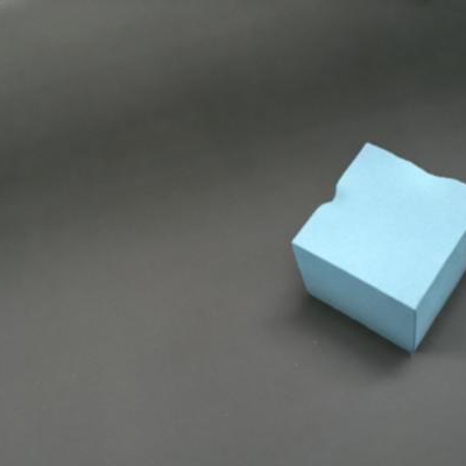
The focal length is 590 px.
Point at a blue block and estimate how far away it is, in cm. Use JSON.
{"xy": [395, 277], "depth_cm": 23.7}
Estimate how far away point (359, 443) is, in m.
0.266
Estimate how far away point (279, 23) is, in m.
0.404
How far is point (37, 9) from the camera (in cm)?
47.3
